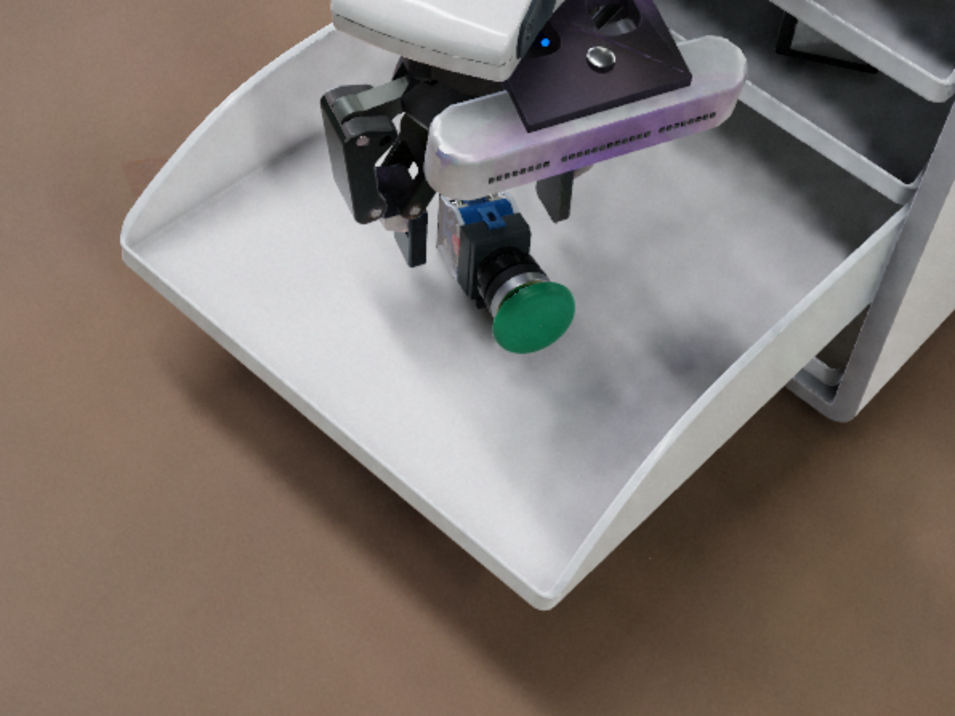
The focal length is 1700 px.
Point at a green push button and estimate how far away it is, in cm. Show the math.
Location: (527, 306)
Edge pixels: (462, 289), (530, 248)
Apparent size = √((530 - 462)² + (289 - 248)²) = 79 px
Real size ≈ 3.6 cm
Distance from the camera = focal length × real size / apparent size = 1700 × 3.6 / 79 = 77.5 cm
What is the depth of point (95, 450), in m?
0.777
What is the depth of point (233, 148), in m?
0.767
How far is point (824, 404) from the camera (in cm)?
85.5
